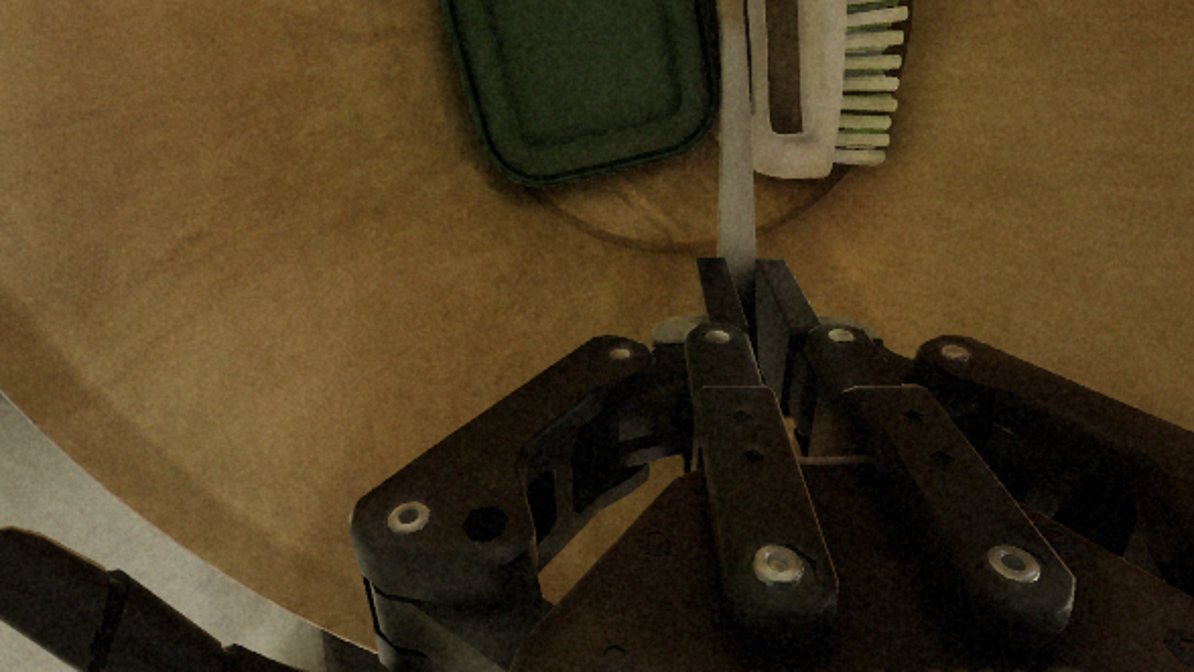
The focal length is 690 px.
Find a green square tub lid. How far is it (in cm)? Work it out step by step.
Pixel: (626, 35)
Edge pixels: (457, 69), (708, 6)
Span in pixels = √((708 - 457)² + (69 - 6)²) = 259 px
True span ≈ 8.7 cm
Depth = focal length × true span / span in pixels = 690 × 8.7 / 259 = 23.2 cm
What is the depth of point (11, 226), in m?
0.126
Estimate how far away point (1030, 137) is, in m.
0.208
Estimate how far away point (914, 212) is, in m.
0.233
